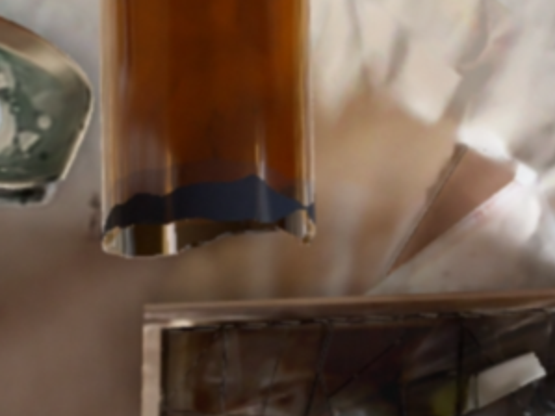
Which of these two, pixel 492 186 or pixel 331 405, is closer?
pixel 331 405

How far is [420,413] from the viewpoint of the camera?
244 mm

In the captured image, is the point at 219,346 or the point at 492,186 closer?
the point at 219,346

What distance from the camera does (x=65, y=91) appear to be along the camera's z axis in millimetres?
254

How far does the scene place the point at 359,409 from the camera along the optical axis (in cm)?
23.7

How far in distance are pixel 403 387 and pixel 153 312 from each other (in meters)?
0.106

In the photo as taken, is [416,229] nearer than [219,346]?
No

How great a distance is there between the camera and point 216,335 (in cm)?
23.3

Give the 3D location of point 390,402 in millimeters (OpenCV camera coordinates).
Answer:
(47, 81, 241)

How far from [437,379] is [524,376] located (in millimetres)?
40

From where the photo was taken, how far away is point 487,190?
0.295 m

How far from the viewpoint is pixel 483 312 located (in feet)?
0.857

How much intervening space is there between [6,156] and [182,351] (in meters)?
0.100

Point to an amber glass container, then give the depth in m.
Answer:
[195, 130], 0.194 m

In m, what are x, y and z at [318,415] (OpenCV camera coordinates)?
(0.016, 0.083, 0.234)

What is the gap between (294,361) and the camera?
23.6cm

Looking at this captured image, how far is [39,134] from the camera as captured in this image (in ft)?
0.822

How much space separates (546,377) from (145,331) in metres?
0.182
